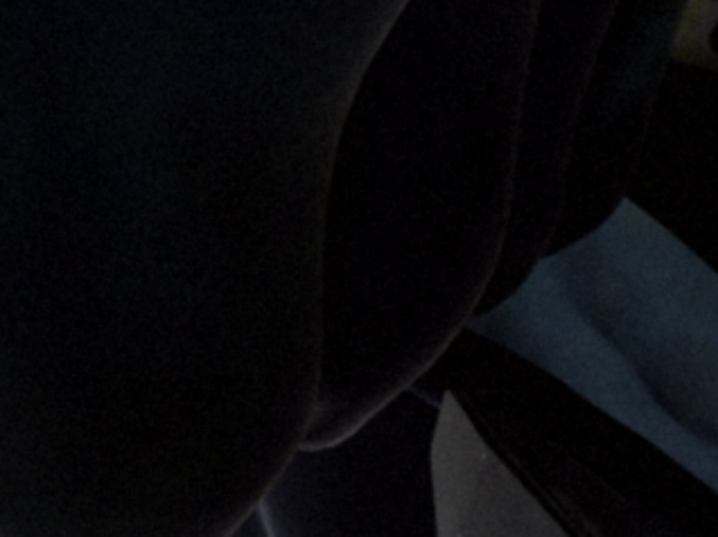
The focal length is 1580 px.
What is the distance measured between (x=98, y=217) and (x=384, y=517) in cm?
14.4

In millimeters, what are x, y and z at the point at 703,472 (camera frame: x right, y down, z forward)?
(61, 36, 291)

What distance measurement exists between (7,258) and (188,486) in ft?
0.123

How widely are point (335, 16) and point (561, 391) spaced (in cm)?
14.7

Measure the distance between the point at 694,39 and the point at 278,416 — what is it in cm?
26.1

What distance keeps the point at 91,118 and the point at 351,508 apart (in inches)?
6.35

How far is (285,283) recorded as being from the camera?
155 mm

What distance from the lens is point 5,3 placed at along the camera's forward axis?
0.122m

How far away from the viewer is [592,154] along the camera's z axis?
24.2 cm

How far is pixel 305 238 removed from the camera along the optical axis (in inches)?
6.03

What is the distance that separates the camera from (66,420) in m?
0.163

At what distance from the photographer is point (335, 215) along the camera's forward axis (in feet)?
0.544

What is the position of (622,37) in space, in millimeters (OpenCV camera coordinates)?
(35, -31, 218)

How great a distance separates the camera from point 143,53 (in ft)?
0.389

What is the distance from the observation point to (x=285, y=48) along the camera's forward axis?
11.8 cm

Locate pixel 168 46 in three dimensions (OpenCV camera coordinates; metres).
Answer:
(-0.014, -0.017, 0.117)

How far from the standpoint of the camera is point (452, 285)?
0.584 feet
